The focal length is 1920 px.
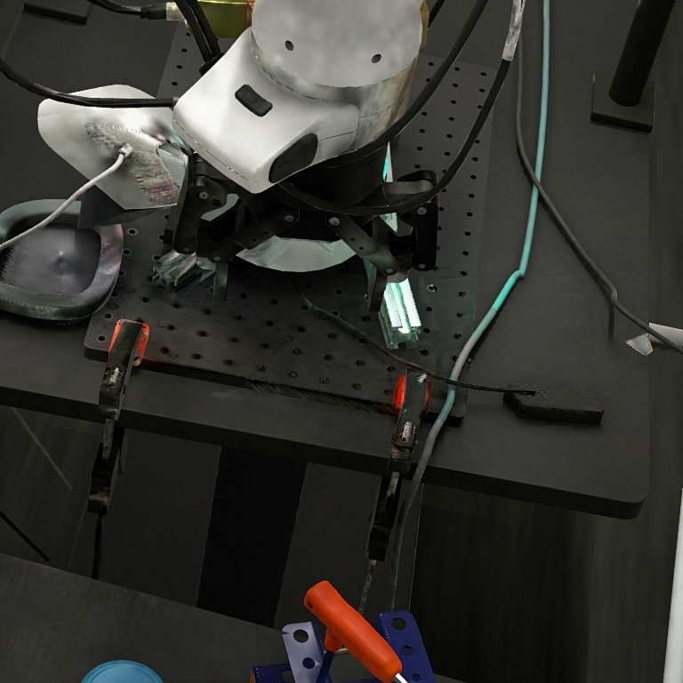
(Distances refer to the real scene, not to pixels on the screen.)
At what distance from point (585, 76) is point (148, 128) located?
0.60 meters

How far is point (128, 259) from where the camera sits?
5.165 ft

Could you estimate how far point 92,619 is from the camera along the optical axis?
1351mm

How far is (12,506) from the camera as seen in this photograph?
262.9 centimetres

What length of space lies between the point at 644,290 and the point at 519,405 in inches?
8.11

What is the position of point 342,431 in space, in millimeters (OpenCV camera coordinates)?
(1, 70, 1495)

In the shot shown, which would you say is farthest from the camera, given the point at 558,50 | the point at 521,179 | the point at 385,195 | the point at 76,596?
the point at 558,50

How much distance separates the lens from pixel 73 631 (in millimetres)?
1341

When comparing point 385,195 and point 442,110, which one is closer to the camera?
point 385,195

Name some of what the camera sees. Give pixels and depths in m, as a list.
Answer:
- flat black box (537, 408): 1.523 m

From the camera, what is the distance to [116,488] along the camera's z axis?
2.31m

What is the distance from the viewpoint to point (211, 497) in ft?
7.61

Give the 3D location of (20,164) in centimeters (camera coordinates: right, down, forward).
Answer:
(-27.7, -15.3, 165.3)

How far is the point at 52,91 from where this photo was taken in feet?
3.35

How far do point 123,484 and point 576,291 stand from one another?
840mm

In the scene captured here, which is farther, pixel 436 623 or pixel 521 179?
pixel 436 623

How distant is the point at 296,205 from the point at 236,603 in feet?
3.24

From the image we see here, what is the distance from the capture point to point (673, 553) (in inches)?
108.92
